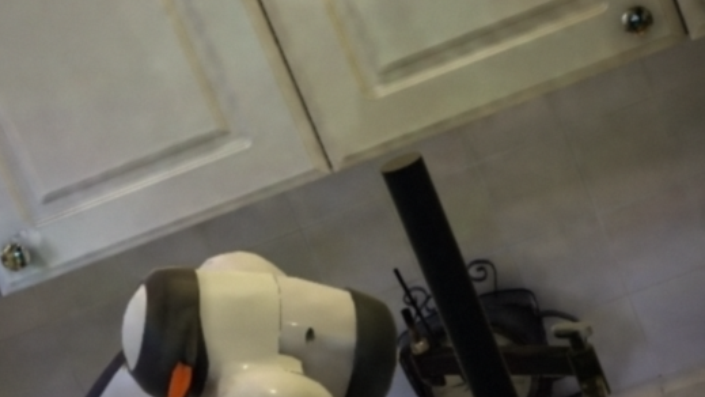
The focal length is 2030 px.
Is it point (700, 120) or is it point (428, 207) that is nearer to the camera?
point (428, 207)

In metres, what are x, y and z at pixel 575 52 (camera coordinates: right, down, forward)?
(0.223, -0.146, 2.036)

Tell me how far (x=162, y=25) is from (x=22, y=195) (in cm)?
24.0

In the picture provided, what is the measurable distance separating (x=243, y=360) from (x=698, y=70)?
0.99 meters

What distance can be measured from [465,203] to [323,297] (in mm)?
852

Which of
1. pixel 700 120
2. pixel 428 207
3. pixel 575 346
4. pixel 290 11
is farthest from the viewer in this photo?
pixel 700 120

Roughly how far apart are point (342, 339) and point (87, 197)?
622mm

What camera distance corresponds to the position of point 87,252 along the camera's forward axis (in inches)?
83.87

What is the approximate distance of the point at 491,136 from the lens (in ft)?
7.83

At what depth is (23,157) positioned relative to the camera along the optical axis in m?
2.10

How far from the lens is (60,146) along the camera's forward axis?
209.4cm

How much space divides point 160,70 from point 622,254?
66.2cm

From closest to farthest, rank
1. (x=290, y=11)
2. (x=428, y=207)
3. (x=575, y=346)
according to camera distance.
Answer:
(x=428, y=207) → (x=575, y=346) → (x=290, y=11)

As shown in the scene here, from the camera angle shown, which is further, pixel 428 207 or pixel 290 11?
pixel 290 11

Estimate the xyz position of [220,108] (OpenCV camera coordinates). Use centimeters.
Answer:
(-13.5, -9.2, 207.6)

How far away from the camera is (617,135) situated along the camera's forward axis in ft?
7.81

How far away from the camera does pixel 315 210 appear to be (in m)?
2.43

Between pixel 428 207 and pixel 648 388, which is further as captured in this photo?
pixel 648 388

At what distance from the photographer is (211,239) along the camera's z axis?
2.44 metres

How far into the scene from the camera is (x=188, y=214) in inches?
83.10

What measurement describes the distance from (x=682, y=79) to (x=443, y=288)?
110.9 centimetres

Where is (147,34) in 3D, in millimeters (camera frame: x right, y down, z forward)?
(-207, -165, 2051)

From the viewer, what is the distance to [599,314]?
2.45 m
